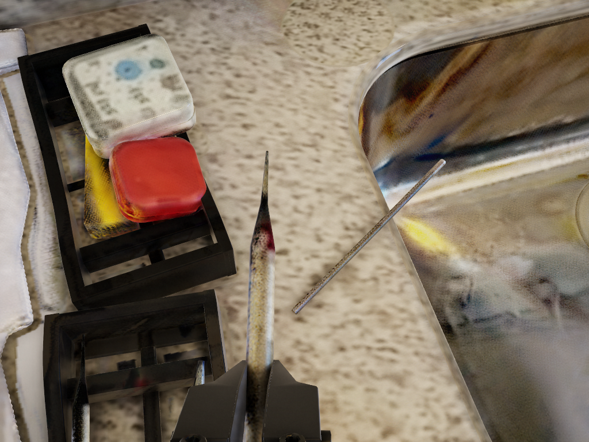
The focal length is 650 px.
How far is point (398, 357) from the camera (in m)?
0.34
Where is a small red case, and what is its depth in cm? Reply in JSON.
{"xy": [165, 178], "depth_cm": 36.0}
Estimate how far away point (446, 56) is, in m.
0.48
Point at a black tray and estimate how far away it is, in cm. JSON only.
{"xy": [183, 323], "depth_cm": 34.3}
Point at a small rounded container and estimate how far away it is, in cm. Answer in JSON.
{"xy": [157, 105], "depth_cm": 36.8}
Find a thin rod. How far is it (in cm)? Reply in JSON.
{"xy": [390, 215], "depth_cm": 38.0}
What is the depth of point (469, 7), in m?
0.47
